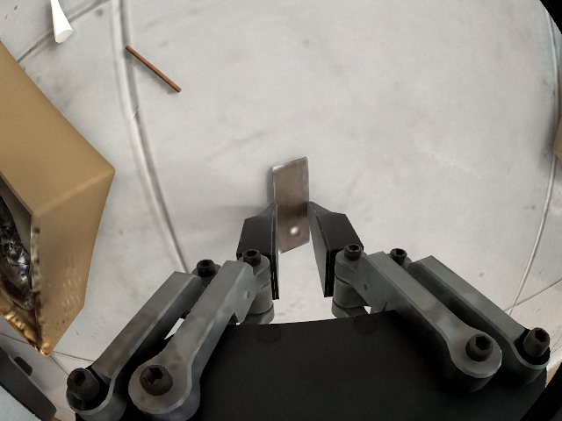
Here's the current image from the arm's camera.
<question>From the camera, how far is the surface at <29, 216> in meters?</question>
<answer>Close to 0.091 meters.</answer>
<question>Range to the thin rod seen at <147, 62> in meters?</question>
<answer>Estimated at 0.104 meters.</answer>
<question>If you stretched a string from the surface at <29, 216> straight to the brown box seen at <28, 124>, how long would it be in meters?</question>
<answer>0.048 meters or so.</answer>
<question>Can you measure the white cone cap seen at <58, 18> to the thin rod seen at <147, 62> in meters?</question>
<answer>Around 0.077 meters.</answer>
<question>which one is more distant the surface at <41, 180> or the surface at <67, 136></question>
<answer>The surface at <67, 136> is the farther one.</answer>
<question>Where along the depth axis is the surface at <46, 119>, counting from the camera in meters?</question>
<answer>I'd say 0.098 meters.</answer>
<question>What depth would a depth sensor at the camera report for the surface at <30, 163> in meters?</question>
<answer>That's 0.076 meters.</answer>
